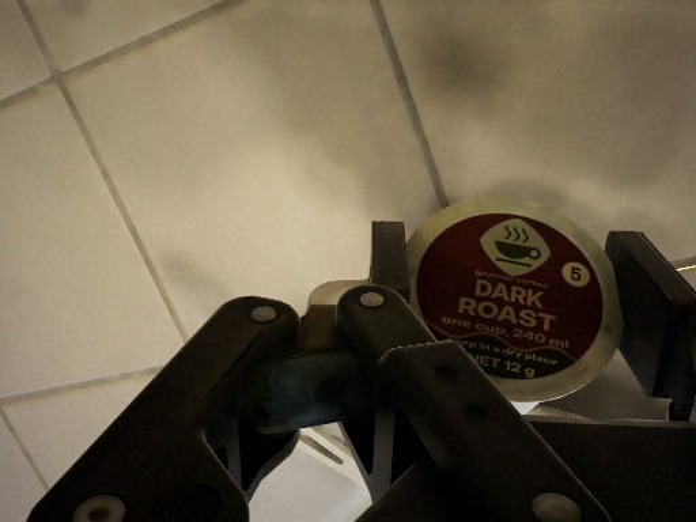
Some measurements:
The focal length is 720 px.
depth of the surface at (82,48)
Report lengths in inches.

About 9.2 in.

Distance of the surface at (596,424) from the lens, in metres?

About 0.100 m.

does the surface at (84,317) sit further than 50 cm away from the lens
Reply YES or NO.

NO.

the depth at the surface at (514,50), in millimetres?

About 194 mm.

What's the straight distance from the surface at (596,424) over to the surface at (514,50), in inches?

About 4.8 in.

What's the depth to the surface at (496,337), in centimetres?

About 15.3 cm.

